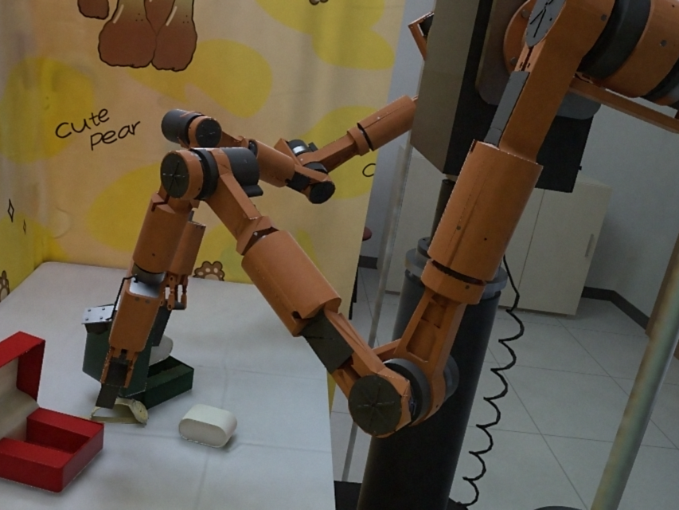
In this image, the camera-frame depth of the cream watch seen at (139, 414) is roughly 91 centimeters.
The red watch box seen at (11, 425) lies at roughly 81 centimeters from the camera.
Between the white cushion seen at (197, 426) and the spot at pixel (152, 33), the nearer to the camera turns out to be the white cushion seen at (197, 426).
